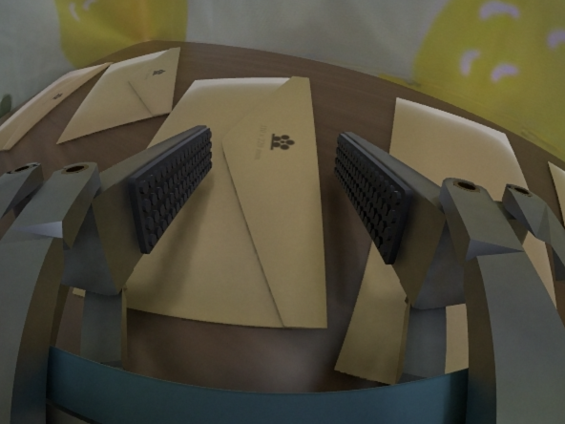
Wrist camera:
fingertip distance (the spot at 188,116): 0.09 metres
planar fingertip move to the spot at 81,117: 0.18 metres to the left, 0.02 metres up
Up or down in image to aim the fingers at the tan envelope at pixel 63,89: Up
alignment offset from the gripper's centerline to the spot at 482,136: 0.16 metres to the right, 0.01 metres up
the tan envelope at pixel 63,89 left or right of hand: Left
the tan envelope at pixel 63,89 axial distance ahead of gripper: 0.17 metres
